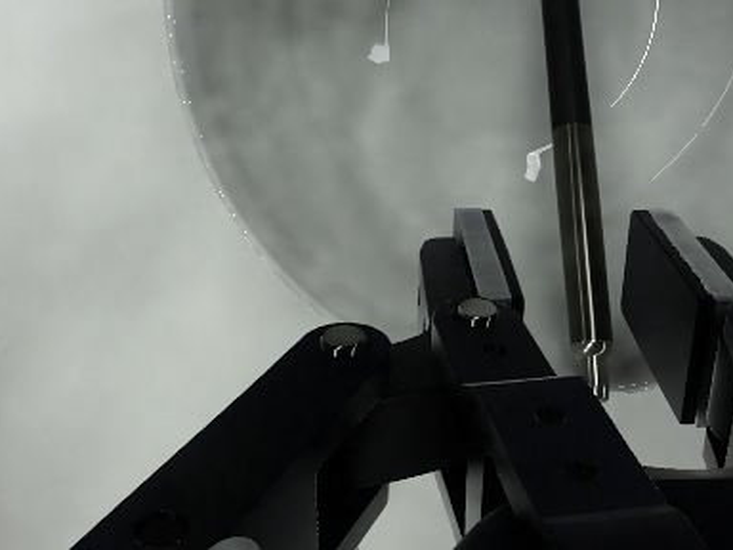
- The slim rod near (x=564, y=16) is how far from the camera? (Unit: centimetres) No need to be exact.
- ~20 centimetres
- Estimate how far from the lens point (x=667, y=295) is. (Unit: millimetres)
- ~144 millimetres
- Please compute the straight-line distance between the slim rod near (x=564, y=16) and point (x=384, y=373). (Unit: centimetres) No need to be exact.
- ~12 centimetres
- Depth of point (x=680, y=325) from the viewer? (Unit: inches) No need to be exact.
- ~5 inches
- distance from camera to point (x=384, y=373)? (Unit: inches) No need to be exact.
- ~4 inches
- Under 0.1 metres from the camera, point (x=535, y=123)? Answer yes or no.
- No
